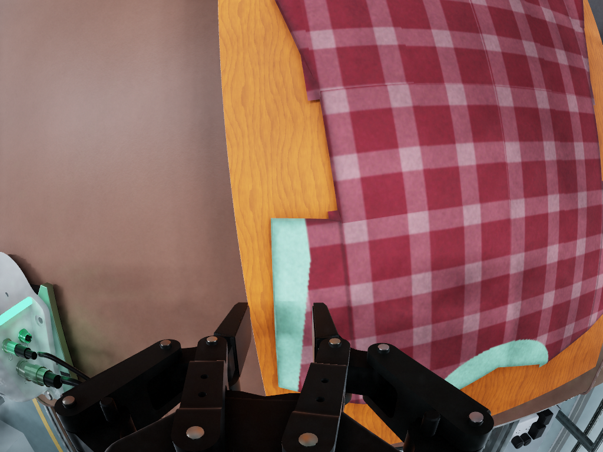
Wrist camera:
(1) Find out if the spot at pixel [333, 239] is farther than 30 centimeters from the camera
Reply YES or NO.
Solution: NO
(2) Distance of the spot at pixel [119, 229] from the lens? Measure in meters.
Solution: Its depth is about 0.280 meters.
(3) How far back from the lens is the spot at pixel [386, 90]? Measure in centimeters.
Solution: Looks like 16.8 centimeters.
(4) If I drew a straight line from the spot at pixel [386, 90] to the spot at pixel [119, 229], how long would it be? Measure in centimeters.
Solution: 27.8 centimeters or so.
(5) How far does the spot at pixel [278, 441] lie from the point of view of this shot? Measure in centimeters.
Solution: 6.6 centimeters or so.
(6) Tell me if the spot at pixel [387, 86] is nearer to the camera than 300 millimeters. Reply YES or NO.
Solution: YES
